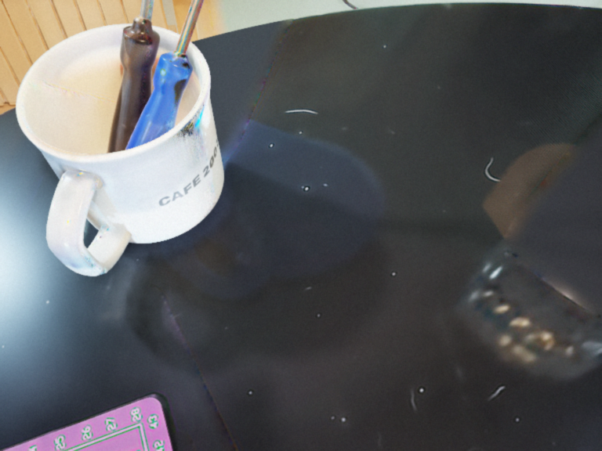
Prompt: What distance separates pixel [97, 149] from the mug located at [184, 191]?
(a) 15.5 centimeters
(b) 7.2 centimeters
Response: (b) 7.2 centimeters

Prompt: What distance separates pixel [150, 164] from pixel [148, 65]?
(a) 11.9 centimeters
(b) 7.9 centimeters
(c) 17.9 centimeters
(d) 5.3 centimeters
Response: (d) 5.3 centimeters

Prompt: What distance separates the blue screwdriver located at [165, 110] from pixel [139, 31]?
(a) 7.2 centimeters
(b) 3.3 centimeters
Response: (b) 3.3 centimeters

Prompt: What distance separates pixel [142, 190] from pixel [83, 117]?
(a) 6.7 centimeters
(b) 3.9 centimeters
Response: (a) 6.7 centimeters

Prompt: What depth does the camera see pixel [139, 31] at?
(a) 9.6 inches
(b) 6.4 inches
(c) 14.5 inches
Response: (a) 9.6 inches

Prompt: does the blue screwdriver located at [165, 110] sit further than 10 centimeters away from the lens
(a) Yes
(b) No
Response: (a) Yes

